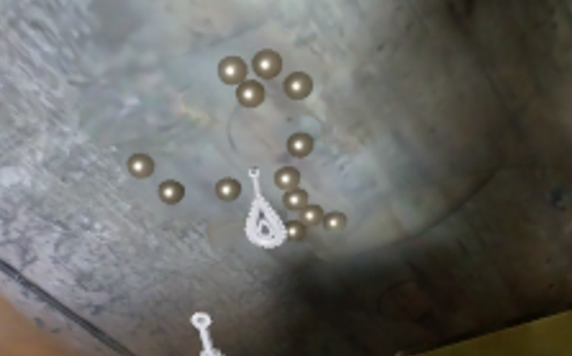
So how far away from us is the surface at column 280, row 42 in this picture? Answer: 129 millimeters
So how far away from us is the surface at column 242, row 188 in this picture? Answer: 150 millimeters
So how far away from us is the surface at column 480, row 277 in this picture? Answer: 176 millimeters
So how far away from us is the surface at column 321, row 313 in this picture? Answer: 179 millimeters
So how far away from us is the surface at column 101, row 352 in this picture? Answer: 180 millimeters
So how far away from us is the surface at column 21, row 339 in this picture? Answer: 174 millimeters
